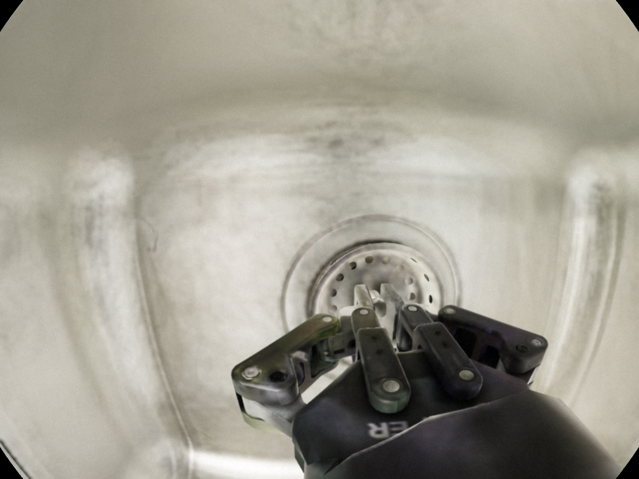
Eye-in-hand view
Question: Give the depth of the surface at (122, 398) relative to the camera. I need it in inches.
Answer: Roughly 5.6 inches from the viewpoint.

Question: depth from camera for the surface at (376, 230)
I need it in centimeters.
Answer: 15.3 centimeters from the camera.

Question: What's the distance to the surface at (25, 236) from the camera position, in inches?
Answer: Somewhere near 3.2 inches.

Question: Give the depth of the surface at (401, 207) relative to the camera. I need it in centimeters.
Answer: It's roughly 15.0 centimeters from the lens.

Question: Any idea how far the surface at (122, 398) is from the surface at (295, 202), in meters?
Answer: Close to 0.209 meters.

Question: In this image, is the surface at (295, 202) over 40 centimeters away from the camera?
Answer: no

